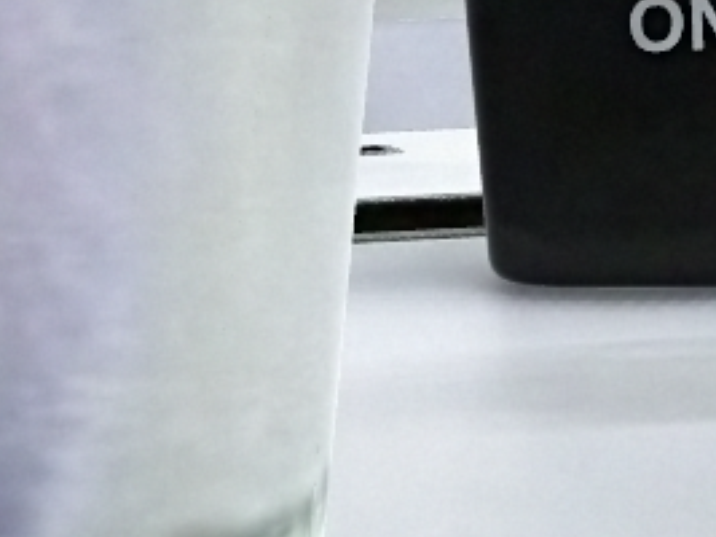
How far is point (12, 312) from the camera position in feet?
0.539

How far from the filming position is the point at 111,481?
6.73 inches

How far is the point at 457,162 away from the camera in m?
1.059

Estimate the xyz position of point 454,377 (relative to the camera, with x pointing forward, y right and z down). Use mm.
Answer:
(414, 25, 28)

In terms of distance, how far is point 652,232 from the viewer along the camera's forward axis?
1.721ft

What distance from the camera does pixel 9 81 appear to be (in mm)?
158

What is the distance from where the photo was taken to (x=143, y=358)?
169 mm

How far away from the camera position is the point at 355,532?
0.951ft

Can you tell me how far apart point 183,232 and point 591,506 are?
156mm

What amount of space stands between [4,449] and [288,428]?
0.110 feet

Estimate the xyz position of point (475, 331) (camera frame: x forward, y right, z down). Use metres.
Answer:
(0.474, 0.034, 0.018)

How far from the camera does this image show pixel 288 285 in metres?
0.179
